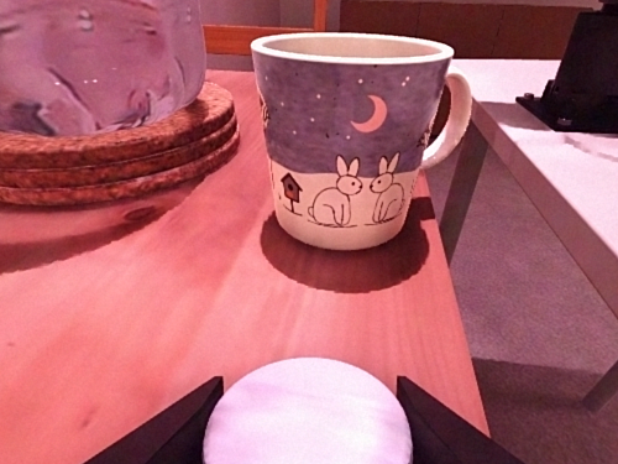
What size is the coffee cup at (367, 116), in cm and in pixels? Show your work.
True size ≈ 10.5 cm
Opposite edges: (355, 34), (386, 241)
Size in the image = √((386 - 355)² + (241 - 34)²) = 209 px
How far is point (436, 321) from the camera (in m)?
0.127
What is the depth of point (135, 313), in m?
0.127
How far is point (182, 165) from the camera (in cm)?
20.6
